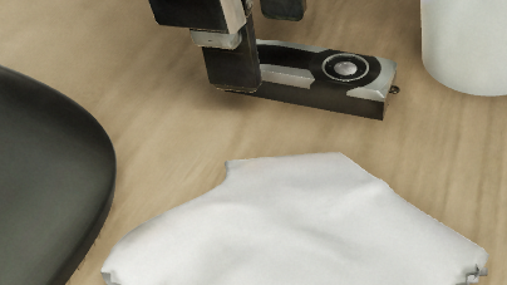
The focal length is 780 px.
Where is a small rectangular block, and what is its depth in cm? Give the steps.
Location: (291, 72)
Opposite edges: (309, 106), (320, 47)
Size in pixels = √((320 - 309)² + (106 - 47)²) = 60 px
Actual size ≈ 2.9 cm
Depth = focal length × actual size / size in pixels = 780 × 2.9 / 60 = 37.7 cm
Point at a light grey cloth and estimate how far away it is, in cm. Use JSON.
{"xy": [304, 235], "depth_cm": 28.6}
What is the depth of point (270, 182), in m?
0.308
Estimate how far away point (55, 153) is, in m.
0.298
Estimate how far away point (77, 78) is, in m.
0.372
